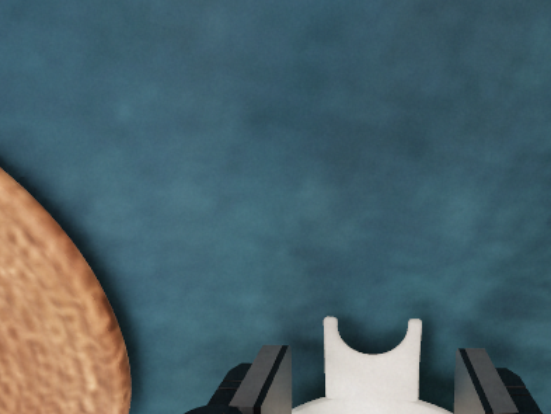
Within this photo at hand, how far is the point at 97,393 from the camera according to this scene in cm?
16.7

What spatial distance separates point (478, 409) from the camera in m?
0.115

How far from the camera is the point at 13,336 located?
0.162 metres

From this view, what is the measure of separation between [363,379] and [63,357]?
80 millimetres

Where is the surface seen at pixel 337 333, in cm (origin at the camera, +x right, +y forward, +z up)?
(1.6, 14.9, -3.3)

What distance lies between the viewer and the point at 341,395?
0.156m

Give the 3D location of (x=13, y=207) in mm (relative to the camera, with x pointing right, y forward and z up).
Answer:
(-60, 144, 0)

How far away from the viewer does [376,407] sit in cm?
15.6

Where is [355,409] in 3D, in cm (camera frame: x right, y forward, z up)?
(2.2, 15.8, -5.5)

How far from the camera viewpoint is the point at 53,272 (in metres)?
0.151

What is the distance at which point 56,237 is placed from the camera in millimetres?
148

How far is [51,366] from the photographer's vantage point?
0.165 meters

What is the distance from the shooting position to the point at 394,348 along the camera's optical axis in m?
0.149

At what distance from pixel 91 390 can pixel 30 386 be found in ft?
0.057
